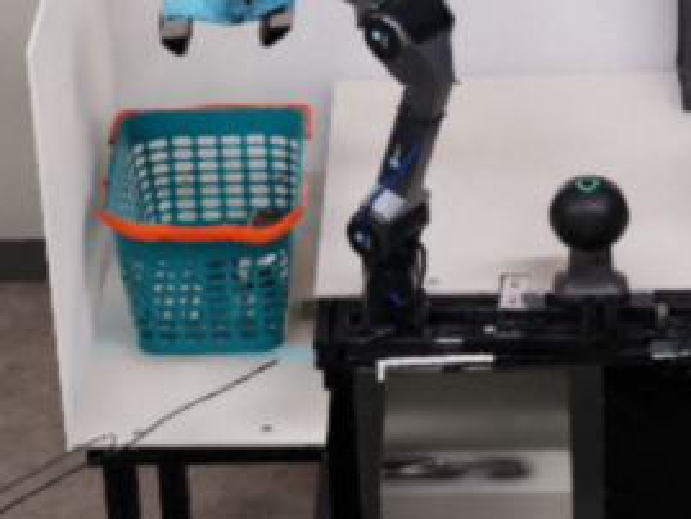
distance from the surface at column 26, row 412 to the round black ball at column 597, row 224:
5.5 ft
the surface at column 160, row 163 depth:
15.3 ft
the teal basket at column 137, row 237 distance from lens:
14.2 ft
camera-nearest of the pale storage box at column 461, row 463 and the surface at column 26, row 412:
the pale storage box at column 461, row 463
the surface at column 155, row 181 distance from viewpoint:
16.0 ft
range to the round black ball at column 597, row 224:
13.6 ft
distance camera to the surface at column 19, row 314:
19.2 ft
